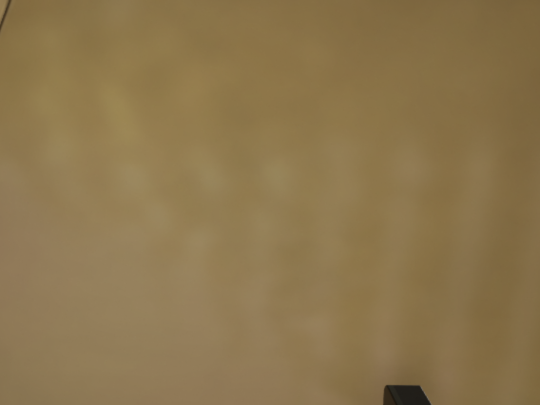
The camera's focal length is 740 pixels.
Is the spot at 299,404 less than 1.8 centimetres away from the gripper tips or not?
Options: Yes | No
No
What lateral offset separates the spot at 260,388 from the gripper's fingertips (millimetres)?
20 millimetres to the right
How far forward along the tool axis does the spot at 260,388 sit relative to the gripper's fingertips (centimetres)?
0.5 centimetres
